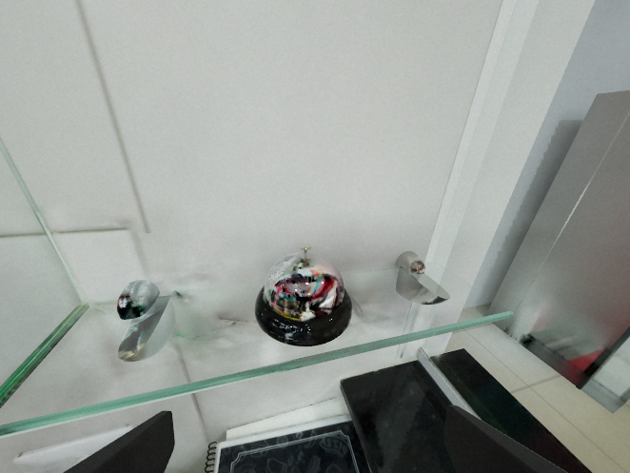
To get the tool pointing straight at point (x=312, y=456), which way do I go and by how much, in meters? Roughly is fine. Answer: Right by 0.00m, down by 0.28m.
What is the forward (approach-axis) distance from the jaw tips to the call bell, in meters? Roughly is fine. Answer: 0.10m.
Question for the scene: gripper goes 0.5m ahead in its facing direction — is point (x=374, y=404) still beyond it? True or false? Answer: False.
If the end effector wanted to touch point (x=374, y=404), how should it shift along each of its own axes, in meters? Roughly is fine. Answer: Right by 0.10m, down by 0.22m, forward by 0.23m.
